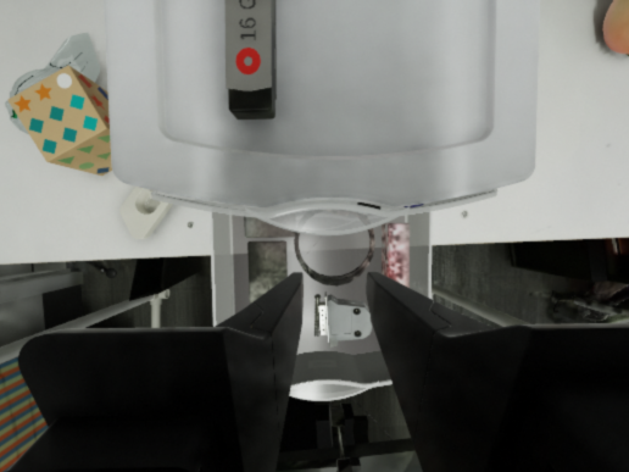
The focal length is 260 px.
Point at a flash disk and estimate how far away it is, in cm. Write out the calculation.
Pixel: (254, 26)
Edge pixels: (225, 59), (276, 59)
Span in the image = 276 − 225 = 51 px
Real span ≈ 1.9 cm
Distance from the camera = focal length × real span ÷ span in the image = 260 × 1.9 ÷ 51 = 9.7 cm
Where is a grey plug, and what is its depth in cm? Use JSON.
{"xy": [351, 320], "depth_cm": 20.6}
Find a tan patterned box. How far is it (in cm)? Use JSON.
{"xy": [70, 135], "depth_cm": 21.3}
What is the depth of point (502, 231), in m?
0.292
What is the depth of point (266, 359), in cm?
5.5
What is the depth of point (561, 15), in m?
0.281
